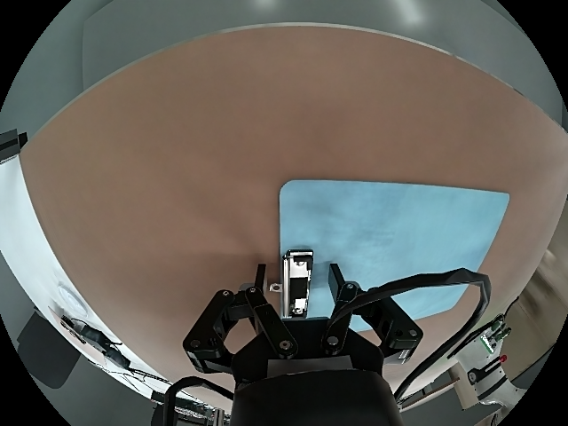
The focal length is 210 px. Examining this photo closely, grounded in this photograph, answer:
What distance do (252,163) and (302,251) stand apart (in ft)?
0.282

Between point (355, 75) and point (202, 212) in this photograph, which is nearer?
point (355, 75)

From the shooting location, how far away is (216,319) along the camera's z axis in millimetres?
112

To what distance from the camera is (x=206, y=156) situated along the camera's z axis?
0.146 meters

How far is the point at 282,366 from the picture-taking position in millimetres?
83

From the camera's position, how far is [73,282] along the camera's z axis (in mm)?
228

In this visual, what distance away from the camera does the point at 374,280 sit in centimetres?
20.6

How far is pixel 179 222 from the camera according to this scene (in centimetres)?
17.1

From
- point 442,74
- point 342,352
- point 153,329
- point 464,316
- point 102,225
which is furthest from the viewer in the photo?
point 464,316

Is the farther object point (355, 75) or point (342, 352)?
point (355, 75)

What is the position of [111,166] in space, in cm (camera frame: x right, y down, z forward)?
(-16.1, -4.3, 14.3)

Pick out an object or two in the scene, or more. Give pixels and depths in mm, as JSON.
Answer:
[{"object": "white round lid", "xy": [69, 297], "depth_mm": 253}]

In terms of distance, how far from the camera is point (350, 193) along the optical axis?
0.521 feet

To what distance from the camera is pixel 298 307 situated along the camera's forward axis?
21.7 cm

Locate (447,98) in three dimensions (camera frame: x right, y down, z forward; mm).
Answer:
(142, -100, 120)

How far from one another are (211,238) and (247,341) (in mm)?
191

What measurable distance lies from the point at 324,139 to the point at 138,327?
41.7 cm

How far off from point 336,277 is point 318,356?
0.264ft
